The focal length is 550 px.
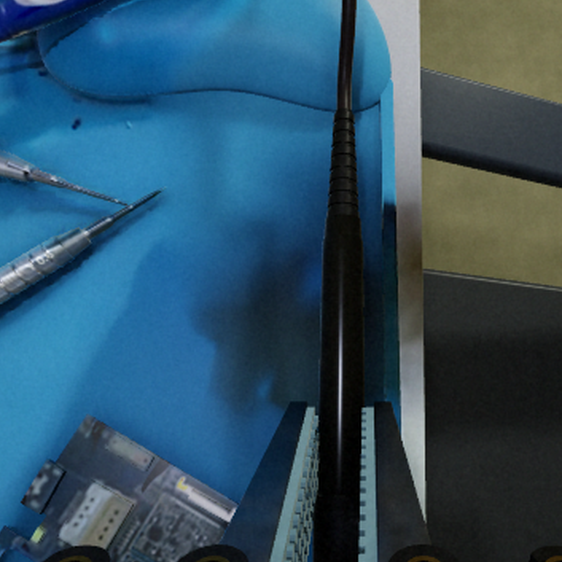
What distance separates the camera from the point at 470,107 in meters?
0.367

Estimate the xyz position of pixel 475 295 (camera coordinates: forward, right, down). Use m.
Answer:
(0.482, 0.178, 0.013)

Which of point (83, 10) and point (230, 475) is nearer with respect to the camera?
point (230, 475)

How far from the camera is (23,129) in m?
0.208

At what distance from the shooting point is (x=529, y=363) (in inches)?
18.19

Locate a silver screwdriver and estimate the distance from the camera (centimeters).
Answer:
(53, 257), 18.4 centimeters

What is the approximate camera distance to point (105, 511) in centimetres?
16.7

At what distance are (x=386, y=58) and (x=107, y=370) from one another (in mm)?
145

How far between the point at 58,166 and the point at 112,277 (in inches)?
1.76

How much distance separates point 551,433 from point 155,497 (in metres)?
0.392

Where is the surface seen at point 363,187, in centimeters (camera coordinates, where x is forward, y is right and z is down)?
(19.5, 3.0, -3.3)

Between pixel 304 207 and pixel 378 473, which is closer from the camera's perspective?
pixel 378 473

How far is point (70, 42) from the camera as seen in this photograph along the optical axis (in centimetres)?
20.3

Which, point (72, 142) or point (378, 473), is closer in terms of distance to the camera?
point (378, 473)

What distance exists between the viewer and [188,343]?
0.184 meters

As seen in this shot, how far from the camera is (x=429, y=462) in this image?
44.7 cm

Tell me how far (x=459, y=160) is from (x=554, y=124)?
79 millimetres

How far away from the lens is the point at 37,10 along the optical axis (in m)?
0.192
